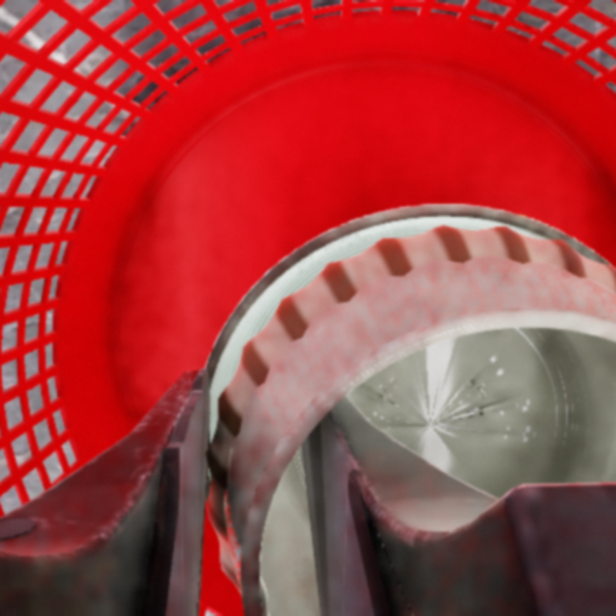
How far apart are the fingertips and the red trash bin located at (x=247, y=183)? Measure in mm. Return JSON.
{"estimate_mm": 88}
